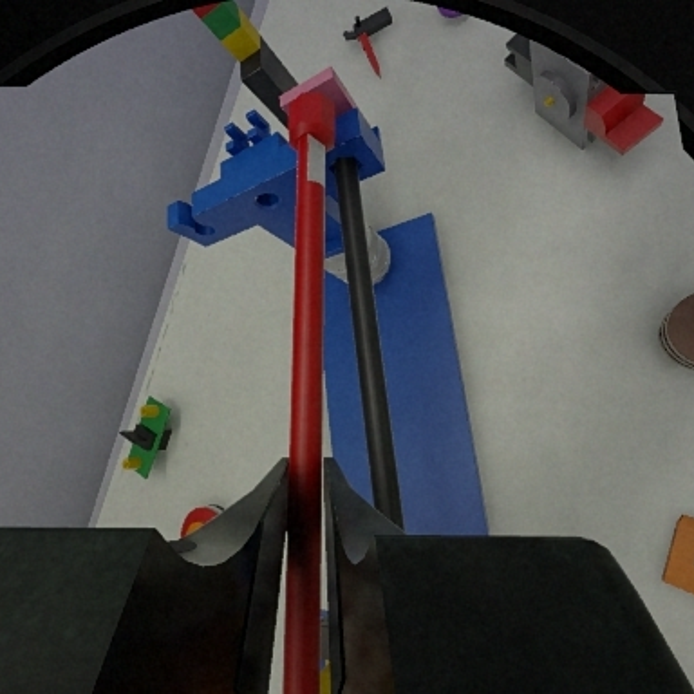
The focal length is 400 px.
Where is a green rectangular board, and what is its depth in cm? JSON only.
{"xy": [154, 412], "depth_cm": 45.1}
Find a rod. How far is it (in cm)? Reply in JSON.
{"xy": [358, 300], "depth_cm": 18.6}
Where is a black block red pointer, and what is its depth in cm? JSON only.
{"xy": [367, 29], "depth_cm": 40.1}
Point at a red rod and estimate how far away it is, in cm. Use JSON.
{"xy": [309, 358], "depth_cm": 14.7}
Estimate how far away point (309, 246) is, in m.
0.158
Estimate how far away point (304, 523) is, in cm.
13.4
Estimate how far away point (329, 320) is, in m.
0.378
